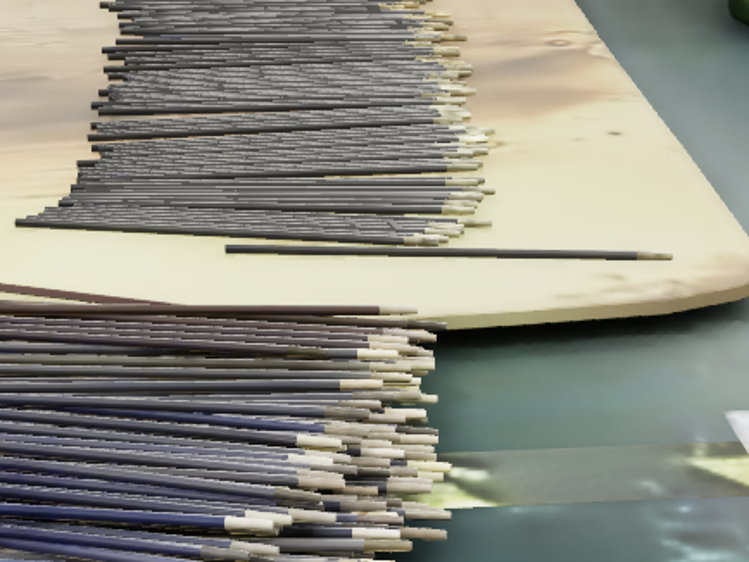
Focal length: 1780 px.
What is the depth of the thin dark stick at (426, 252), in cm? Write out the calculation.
Physical size ≈ 13.3 cm
Endpoints: (224, 249), (672, 256)
Size in the image = √((672 - 224)² + (256 - 249)²) = 448 px
Depth = focal length · physical size / size in the image = 1780 · 13.3 / 448 = 52.8 cm
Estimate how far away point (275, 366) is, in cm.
46.6
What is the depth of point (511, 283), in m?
0.51
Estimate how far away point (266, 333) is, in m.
0.48
